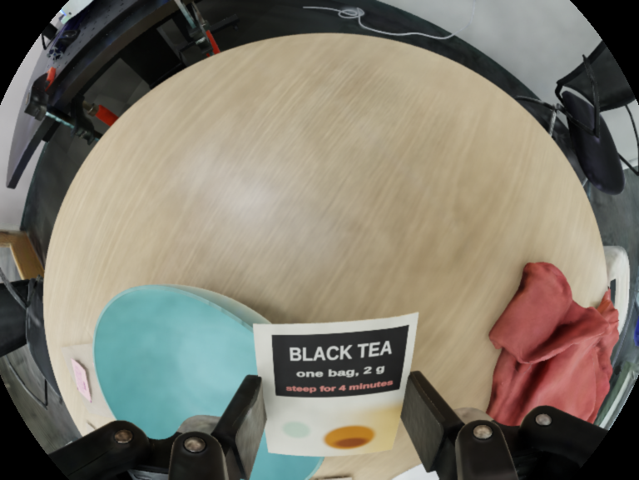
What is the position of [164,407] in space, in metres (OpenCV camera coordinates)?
(-0.138, 0.149, 0.144)

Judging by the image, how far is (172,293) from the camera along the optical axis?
0.441 feet

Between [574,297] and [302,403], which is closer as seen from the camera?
[302,403]

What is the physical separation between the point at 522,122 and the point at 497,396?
28.3 cm

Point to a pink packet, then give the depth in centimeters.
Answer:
(81, 370), 16.2 centimeters

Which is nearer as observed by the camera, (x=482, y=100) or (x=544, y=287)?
(x=544, y=287)

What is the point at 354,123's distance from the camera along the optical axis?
17.5 centimetres

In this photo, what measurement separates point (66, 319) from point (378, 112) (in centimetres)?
43.4

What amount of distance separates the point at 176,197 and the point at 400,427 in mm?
283

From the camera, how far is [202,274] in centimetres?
17.2

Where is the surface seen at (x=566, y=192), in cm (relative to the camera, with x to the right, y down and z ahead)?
(28.8, -5.5, 16.8)

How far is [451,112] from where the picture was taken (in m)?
0.174

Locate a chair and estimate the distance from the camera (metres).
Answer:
(555, 107), 0.494 metres

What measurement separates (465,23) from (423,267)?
1.455m

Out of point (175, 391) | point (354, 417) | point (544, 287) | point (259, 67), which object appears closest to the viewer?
point (354, 417)

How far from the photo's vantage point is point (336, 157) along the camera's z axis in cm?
17.4

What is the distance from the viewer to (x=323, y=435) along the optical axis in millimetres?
74

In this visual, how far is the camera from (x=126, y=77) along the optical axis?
96.8 centimetres

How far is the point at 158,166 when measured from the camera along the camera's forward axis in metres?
0.177
